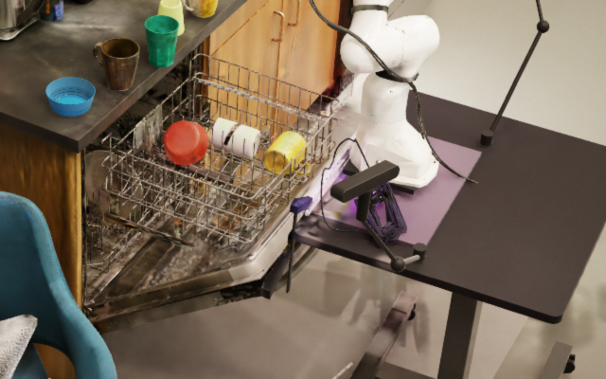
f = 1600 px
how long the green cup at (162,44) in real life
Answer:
Around 0.4 feet.
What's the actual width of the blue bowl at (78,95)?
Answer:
Around 0.4 feet.
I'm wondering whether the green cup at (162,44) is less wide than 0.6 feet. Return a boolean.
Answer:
True
